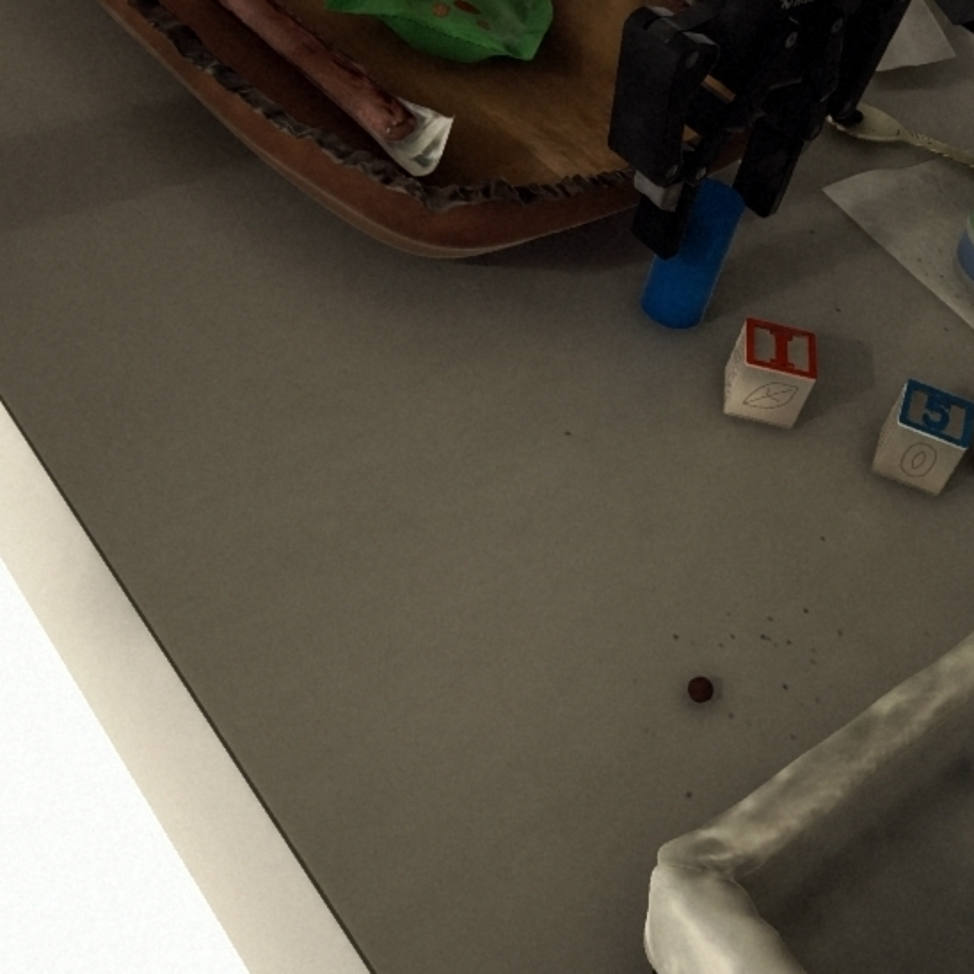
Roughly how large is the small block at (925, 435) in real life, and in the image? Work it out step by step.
Physical size ≈ 4.1 cm
Edges: (905, 485), (943, 391)
Size in the image = √((943 − 905)² + (485 − 391)²) = 101 px
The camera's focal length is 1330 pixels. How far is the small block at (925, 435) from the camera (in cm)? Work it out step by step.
Distance from the camera = focal length × physical size ÷ size in the image = 1330 × 4.1 ÷ 101 = 54.0 cm
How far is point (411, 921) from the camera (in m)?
0.378
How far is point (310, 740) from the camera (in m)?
0.409
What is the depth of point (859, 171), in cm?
70.4
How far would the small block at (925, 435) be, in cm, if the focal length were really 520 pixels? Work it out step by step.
Distance from the camera = focal length × physical size ÷ size in the image = 520 × 4.1 ÷ 101 = 21.1 cm
